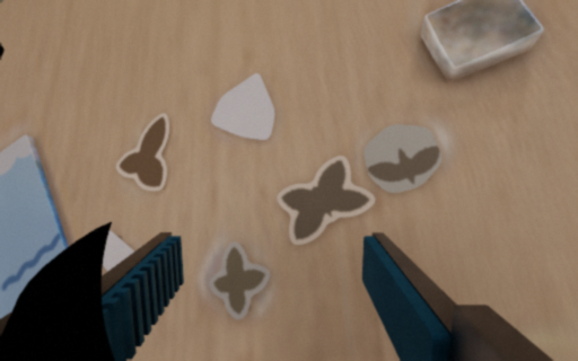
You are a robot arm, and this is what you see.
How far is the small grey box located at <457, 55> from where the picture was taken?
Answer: The small grey box located at <457, 55> sits about 223 millimeters away.
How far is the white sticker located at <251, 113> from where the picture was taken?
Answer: The white sticker located at <251, 113> sits about 270 millimeters away.
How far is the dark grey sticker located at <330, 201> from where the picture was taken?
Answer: The dark grey sticker located at <330, 201> sits about 231 millimeters away.
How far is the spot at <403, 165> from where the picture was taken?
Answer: The spot at <403, 165> sits about 225 millimeters away.
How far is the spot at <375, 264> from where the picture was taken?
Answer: The spot at <375, 264> sits about 86 millimeters away.
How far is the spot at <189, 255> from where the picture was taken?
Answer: The spot at <189, 255> sits about 249 millimeters away.
